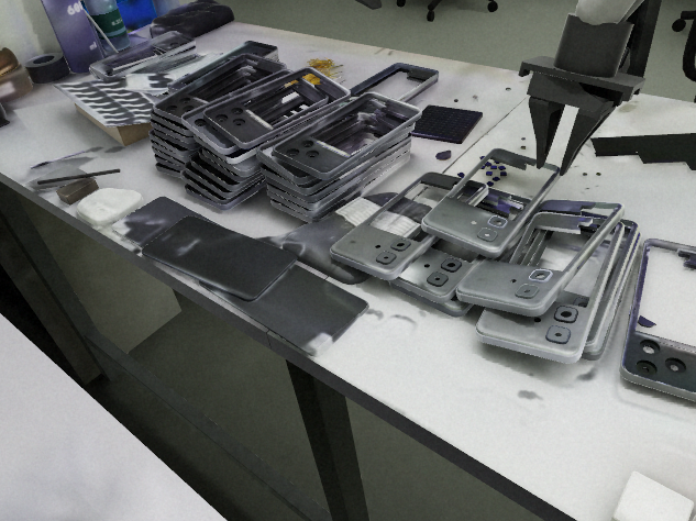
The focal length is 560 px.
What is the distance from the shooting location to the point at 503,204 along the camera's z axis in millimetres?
596

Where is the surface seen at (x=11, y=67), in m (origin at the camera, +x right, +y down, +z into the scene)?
(-0.605, -0.347, 1.000)

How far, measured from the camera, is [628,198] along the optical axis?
594 millimetres

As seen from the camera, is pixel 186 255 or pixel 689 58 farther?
pixel 689 58

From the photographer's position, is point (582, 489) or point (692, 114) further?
point (692, 114)

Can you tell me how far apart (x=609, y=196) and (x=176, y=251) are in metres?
0.472

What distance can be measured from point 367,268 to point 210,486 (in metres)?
0.897

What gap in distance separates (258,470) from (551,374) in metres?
0.734

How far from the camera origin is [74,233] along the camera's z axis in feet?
4.226

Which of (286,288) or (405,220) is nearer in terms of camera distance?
(286,288)

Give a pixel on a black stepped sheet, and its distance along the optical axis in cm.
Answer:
[652,154], 64.7 cm

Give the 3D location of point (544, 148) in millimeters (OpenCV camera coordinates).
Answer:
(199, -113, 562)

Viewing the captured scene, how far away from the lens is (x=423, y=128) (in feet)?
2.452

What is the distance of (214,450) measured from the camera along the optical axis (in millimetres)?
1273

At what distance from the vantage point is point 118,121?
0.778 metres

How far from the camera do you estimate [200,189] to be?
66.7 centimetres

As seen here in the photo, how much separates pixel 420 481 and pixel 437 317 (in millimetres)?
785

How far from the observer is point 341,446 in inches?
26.73
